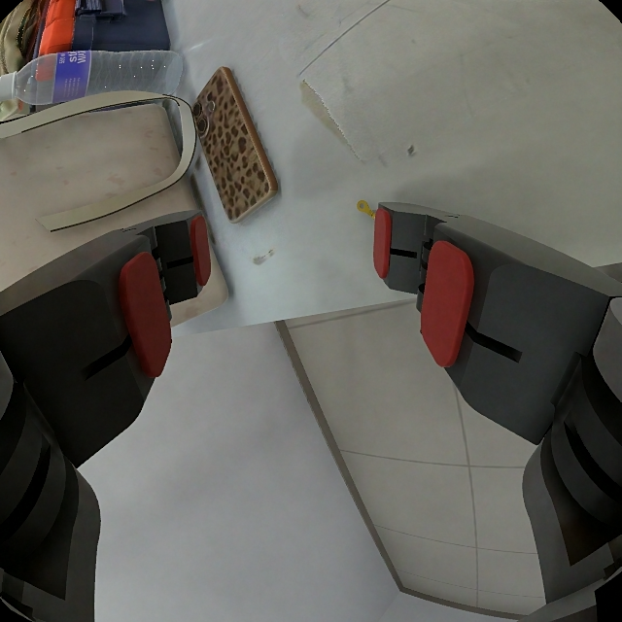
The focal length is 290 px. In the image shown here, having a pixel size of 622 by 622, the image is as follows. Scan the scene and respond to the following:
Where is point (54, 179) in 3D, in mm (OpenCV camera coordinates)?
(-259, -133, 193)

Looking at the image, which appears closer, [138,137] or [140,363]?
[140,363]

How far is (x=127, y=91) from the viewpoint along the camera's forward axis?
203 mm

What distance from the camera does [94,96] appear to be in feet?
0.59

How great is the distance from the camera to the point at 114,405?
5.9cm

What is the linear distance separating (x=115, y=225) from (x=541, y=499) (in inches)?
13.04

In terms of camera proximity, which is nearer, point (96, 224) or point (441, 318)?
point (441, 318)

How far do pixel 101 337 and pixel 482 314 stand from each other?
8.7 cm

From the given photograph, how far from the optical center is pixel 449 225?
0.08 m

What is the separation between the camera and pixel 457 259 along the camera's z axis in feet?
0.22

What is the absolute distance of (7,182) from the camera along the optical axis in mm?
158

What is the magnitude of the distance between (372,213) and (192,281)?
117mm

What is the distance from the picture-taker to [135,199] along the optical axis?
0.23 meters

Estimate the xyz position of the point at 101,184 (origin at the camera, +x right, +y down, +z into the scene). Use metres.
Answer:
(-0.214, -0.130, 0.225)

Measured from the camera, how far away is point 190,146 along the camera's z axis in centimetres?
25.0

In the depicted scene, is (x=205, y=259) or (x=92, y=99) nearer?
(x=205, y=259)

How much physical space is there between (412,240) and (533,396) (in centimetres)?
8.7
